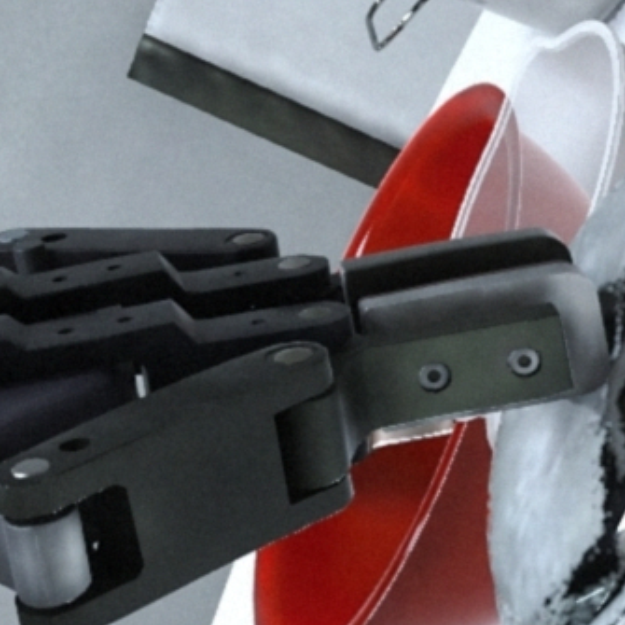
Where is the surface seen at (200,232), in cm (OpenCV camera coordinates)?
(-2.0, -1.4, 46.9)

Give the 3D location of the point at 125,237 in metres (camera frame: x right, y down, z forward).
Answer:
(-0.033, -0.013, 0.472)

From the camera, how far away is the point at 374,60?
1389mm

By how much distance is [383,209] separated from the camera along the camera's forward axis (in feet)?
2.482

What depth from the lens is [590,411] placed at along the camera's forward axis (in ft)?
1.424

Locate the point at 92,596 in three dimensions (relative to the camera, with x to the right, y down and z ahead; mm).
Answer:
(-31, 40, 379)

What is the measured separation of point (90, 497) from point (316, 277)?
0.070 metres

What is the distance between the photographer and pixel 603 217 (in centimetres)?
45.4

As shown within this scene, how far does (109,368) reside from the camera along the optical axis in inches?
16.26

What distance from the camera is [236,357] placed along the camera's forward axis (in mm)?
414

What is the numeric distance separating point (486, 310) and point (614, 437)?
2.9 centimetres

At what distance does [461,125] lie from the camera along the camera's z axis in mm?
717

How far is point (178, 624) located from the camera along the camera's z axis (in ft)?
5.260

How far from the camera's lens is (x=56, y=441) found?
38.1cm

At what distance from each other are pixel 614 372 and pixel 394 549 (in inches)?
12.98
